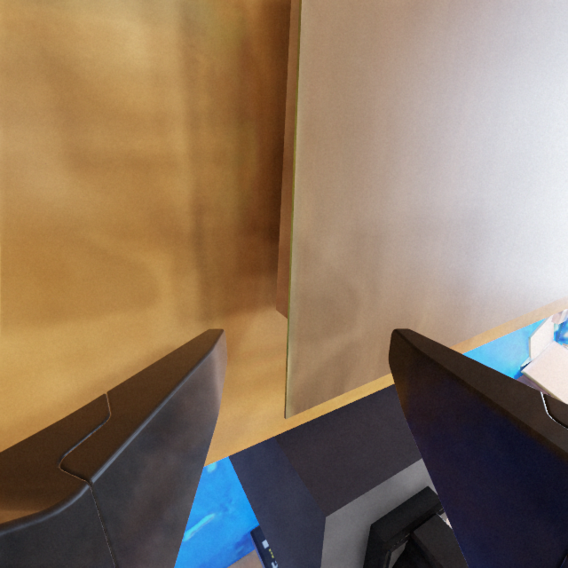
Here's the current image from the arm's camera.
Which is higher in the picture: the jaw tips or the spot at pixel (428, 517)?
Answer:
The jaw tips
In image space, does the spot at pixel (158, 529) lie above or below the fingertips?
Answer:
Below
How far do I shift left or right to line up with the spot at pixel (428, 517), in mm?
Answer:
Right by 92 millimetres
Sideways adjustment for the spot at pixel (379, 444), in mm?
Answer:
Right by 63 millimetres
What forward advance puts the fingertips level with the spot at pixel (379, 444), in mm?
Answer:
102 millimetres
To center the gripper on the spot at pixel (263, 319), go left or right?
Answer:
Left
